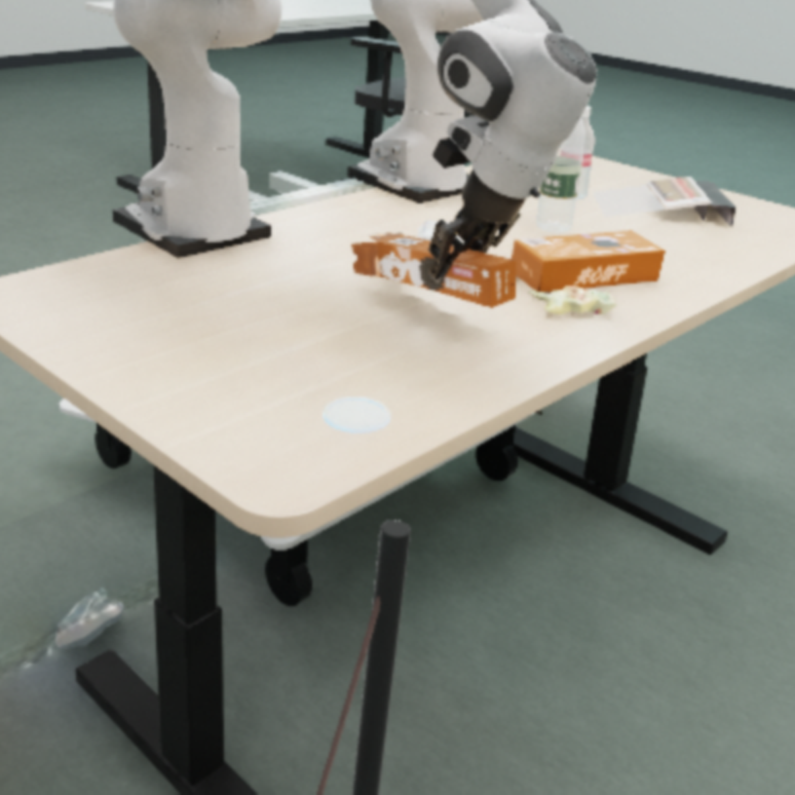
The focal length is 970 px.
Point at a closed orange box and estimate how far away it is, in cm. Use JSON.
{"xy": [602, 266], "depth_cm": 143.0}
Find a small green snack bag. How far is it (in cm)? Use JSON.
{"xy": [602, 298], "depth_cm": 134.8}
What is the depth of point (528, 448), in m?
2.295
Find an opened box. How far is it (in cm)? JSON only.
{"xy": [485, 278], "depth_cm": 120.8}
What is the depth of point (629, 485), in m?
2.174
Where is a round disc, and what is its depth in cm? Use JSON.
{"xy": [335, 411], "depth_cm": 106.4}
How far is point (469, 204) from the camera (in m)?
1.180
